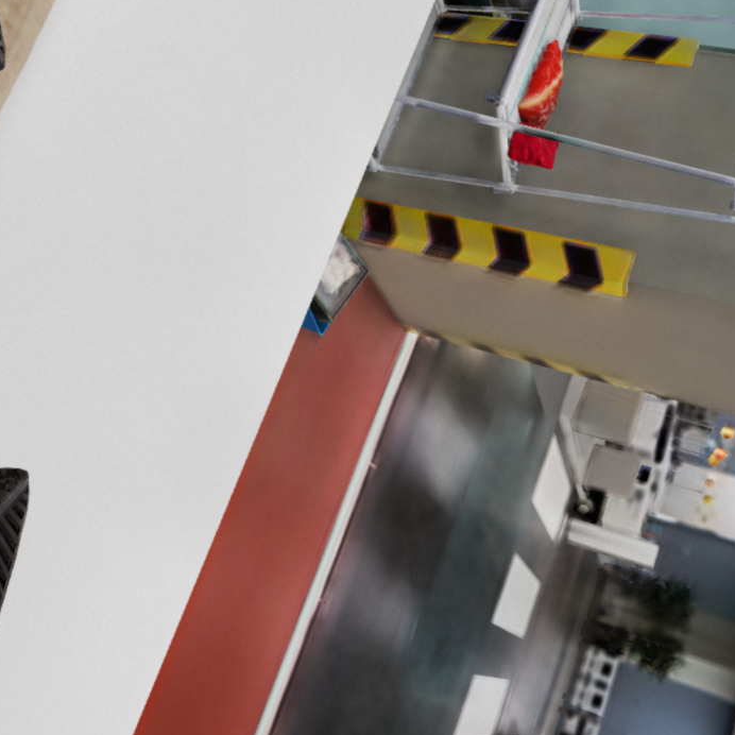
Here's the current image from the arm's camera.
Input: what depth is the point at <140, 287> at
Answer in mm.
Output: Around 461 millimeters.
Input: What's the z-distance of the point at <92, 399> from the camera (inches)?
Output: Somewhere near 17.6 inches.
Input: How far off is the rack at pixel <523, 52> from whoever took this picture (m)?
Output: Somewhere near 2.011 meters.
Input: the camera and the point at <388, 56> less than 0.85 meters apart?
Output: yep
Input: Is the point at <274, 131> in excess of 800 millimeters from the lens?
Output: nope
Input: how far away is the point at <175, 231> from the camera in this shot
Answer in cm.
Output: 47.6 centimeters from the camera.
